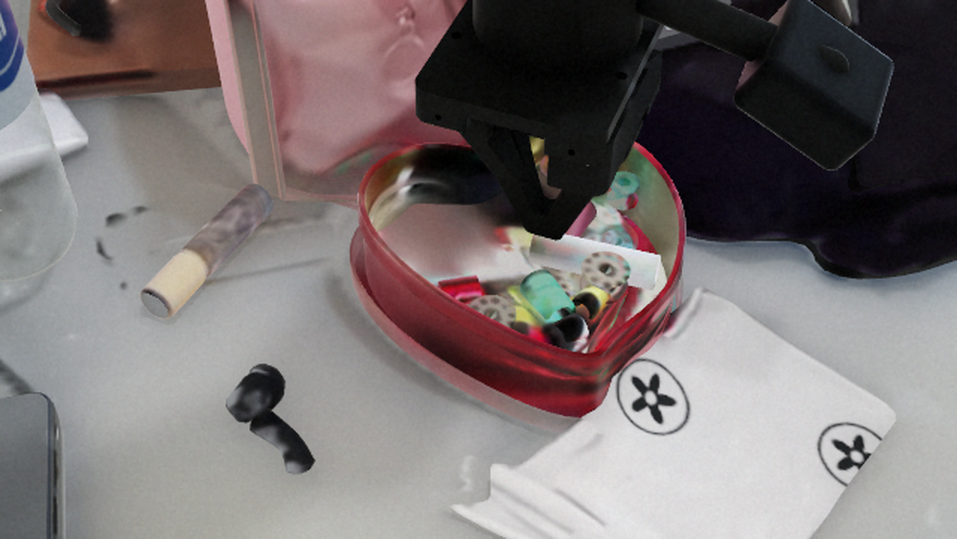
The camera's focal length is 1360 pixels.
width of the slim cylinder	0.016 m
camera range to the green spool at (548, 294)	0.512 m
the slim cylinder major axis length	0.073 m
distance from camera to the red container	0.524 m
